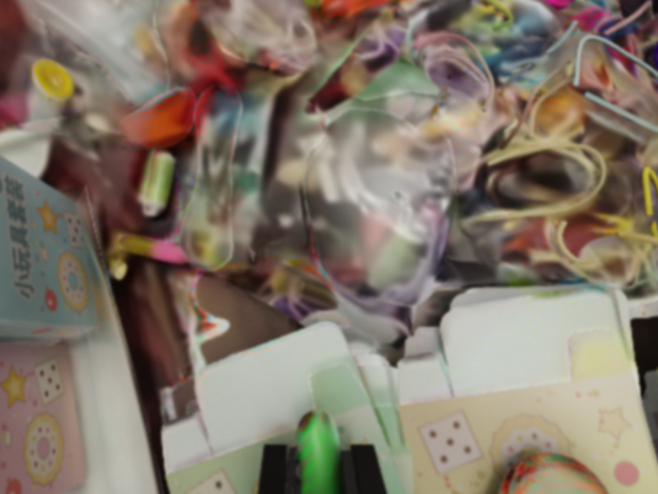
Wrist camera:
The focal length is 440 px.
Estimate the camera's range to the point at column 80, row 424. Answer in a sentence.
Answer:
The point at column 80, row 424 appears at a camera distance of 0.206 m.
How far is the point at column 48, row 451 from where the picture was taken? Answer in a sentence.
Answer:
From the viewpoint of this photo, the point at column 48, row 451 is 0.178 m away.
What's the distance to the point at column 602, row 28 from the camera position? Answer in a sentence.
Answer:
The estimated depth of the point at column 602, row 28 from the camera is 0.212 m.
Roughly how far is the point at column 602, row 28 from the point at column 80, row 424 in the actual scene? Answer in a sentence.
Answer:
distance from the point at column 602, row 28 to the point at column 80, row 424 is roughly 0.311 m
